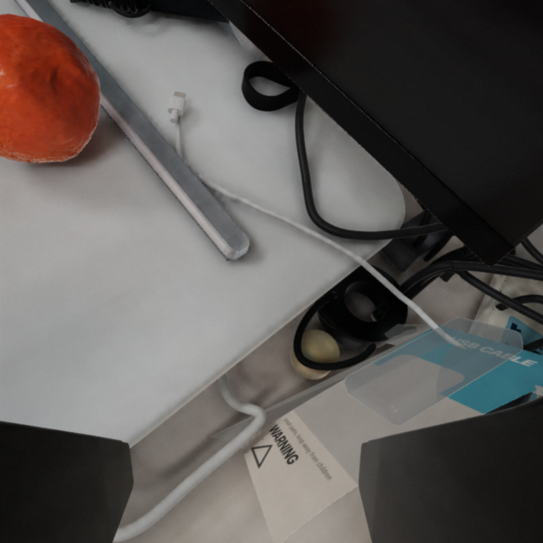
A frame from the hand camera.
Kindly provide the distance between the cable tie near 267,66 and the spot at 290,259. In mm, please. Don't use digits.
one hundred sixty-four millimetres
please estimate depth for the cable tie near 267,66
In mm, please. Don't use digits.
three hundred forty-three millimetres
Compare the spot at 478,115 with the spot at 271,202: which one is closer to the camera?
the spot at 478,115
If you measured straight from the spot at 74,521 to the spot at 131,326 with a ruler, what would you get, in mm? Don't use digits.
one hundred seventy millimetres
Can you tell how far the spot at 47,206 is from the camera, in mm? Don't use digits.
two hundred sixty millimetres
How big is the depth gap between the spot at 290,259 and the spot at 74,521, in mm? Don't use digits.
two hundred three millimetres
